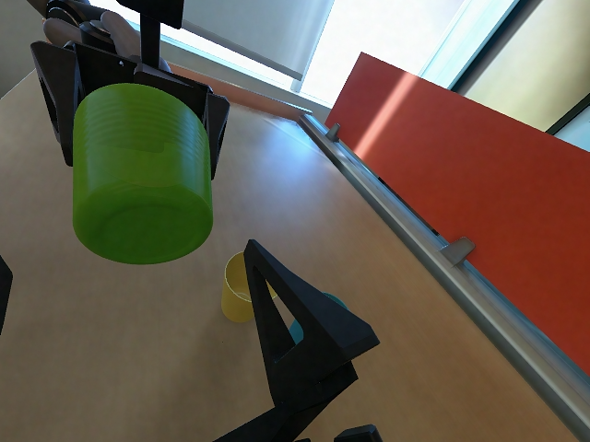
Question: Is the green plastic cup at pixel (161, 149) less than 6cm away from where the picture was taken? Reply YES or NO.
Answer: NO

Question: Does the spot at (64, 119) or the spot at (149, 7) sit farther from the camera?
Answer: the spot at (149, 7)

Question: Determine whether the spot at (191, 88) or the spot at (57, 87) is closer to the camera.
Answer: the spot at (57, 87)

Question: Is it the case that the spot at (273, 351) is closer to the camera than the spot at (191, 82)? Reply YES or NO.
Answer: YES

